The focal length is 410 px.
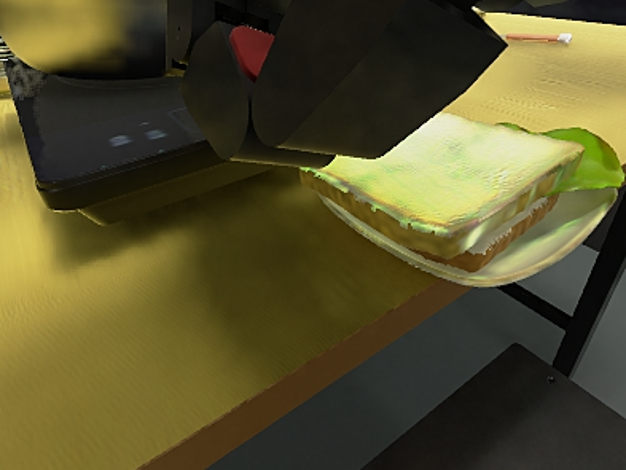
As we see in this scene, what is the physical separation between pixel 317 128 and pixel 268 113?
0.054 feet

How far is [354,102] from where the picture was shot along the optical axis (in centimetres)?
9.7

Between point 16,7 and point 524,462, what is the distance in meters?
0.59

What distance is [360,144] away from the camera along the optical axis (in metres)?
0.12

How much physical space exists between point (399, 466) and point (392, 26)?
46.6cm

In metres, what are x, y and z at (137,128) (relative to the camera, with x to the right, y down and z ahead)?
(-0.104, -0.065, 0.245)

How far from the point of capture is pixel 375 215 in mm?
195

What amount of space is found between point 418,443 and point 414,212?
0.37m

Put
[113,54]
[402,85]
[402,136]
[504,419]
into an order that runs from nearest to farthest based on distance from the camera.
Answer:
[402,85] < [402,136] < [113,54] < [504,419]

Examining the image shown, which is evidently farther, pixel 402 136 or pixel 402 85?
pixel 402 136

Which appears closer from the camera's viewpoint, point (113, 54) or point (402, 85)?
point (402, 85)

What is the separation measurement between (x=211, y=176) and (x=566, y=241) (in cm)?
19.8

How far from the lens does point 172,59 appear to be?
0.527 feet

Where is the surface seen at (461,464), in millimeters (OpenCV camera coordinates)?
(154, 235, 442)

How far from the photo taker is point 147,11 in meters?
0.27

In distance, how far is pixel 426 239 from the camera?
18.0cm

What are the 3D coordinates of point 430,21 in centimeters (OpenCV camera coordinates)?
(2.4, -4.3, 8.0)

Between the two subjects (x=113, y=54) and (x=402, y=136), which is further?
(x=113, y=54)

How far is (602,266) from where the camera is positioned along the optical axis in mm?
770

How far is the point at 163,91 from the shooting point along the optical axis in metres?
0.30

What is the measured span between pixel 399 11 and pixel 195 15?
0.10 m

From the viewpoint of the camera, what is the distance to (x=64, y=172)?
0.20m

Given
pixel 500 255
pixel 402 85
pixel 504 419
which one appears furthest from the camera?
pixel 504 419
